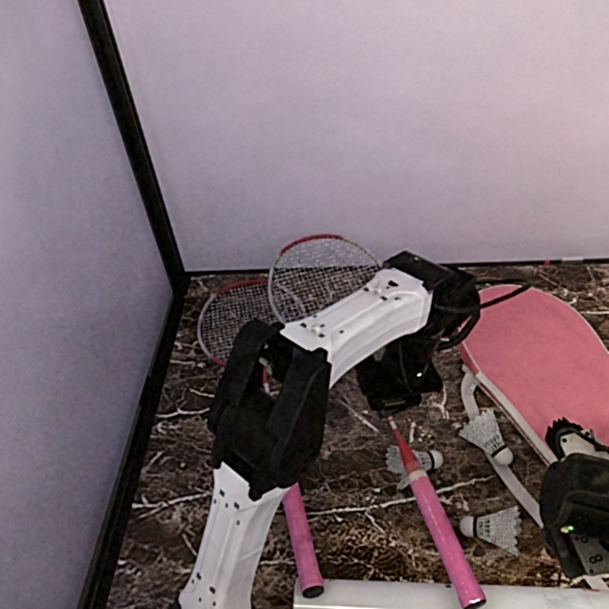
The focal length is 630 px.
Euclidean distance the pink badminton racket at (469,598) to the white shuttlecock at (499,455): 273 millimetres
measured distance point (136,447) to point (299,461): 581 millimetres
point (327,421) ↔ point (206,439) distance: 197 millimetres
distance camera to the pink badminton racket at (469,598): 687 millimetres
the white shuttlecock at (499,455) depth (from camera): 919 millimetres
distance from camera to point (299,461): 562 millimetres
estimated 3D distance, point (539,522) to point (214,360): 564 millimetres
